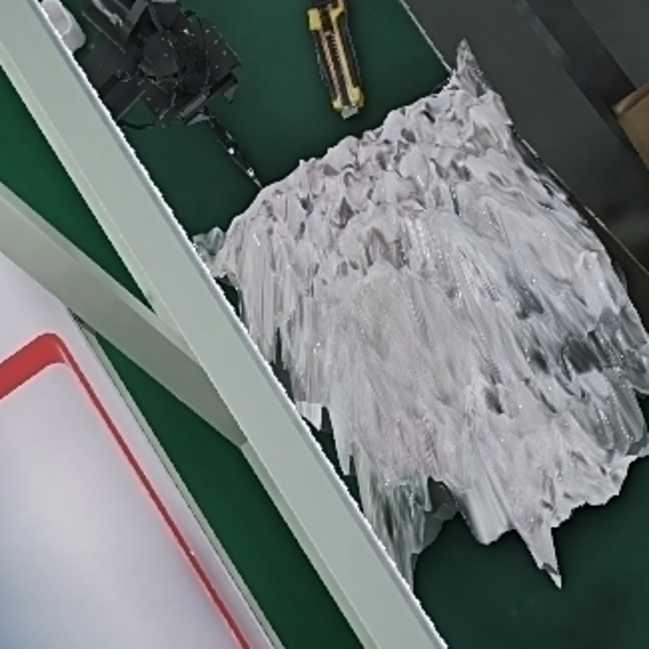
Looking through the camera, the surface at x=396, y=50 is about 4.69 metres away.
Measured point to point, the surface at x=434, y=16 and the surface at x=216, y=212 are 0.91 metres apart.
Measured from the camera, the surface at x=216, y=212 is 4.70 metres away.
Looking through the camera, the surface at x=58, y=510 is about 4.15 metres away.
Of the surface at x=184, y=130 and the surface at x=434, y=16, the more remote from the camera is the surface at x=434, y=16.
